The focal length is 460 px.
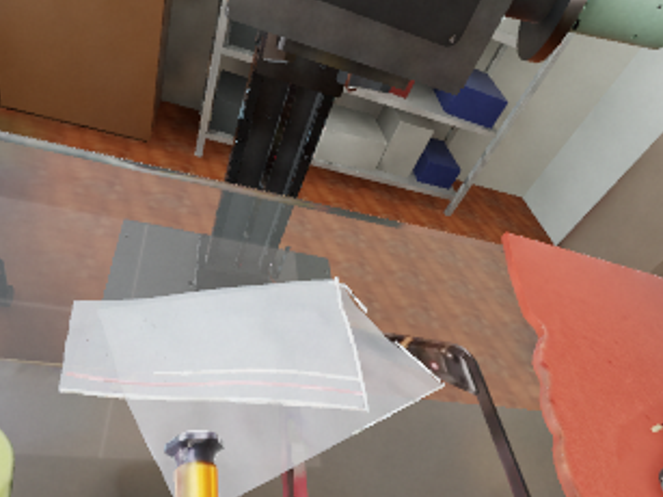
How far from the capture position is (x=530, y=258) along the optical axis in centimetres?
24.1

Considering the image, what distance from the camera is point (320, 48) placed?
51.7 cm

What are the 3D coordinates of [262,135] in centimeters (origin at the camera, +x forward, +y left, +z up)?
(87.7, 13.1, 19.8)

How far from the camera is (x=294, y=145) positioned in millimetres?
901

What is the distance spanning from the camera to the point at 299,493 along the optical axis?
0.11 meters

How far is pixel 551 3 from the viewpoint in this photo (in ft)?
1.81

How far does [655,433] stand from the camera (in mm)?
174

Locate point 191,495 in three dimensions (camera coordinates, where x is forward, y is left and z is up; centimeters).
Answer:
(9.3, 3.1, -5.4)

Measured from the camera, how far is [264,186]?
0.91 metres

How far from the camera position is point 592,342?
205 mm

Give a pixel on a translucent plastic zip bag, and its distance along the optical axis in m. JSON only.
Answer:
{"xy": [249, 385], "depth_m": 0.116}
